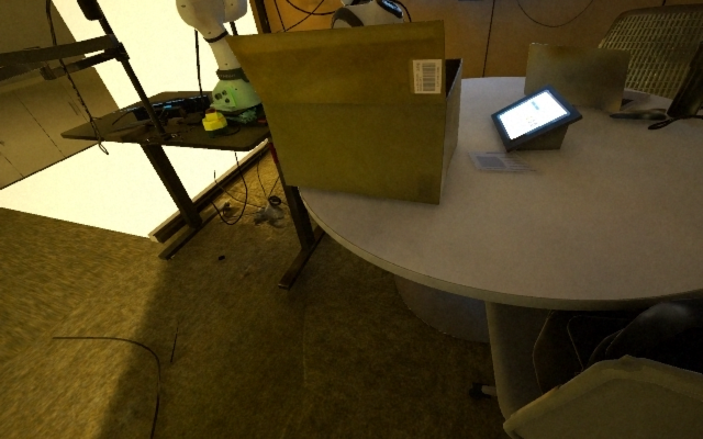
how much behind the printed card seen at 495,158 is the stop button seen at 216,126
Around 16 centimeters
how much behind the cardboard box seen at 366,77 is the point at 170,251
Around 119 centimeters
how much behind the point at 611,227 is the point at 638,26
Around 96 centimeters
